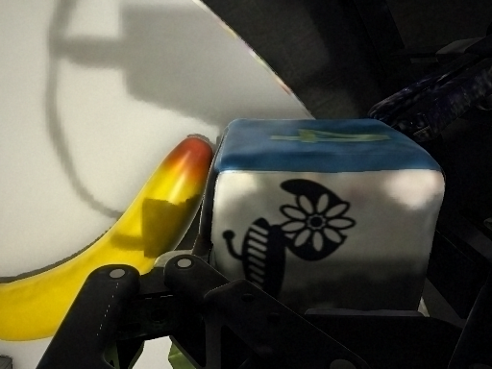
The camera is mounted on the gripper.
Please identify which of pixel (89, 152) and pixel (242, 107) is closest to the gripper fingertips.
pixel (242, 107)
lateral delta fingertips to pixel (116, 187)
A rough figure will do.
left by 0.11 m
Tell me whether the jaws would still fall short of pixel (116, 187) once pushed 0.023 m along their axis. Reply YES or NO.
YES
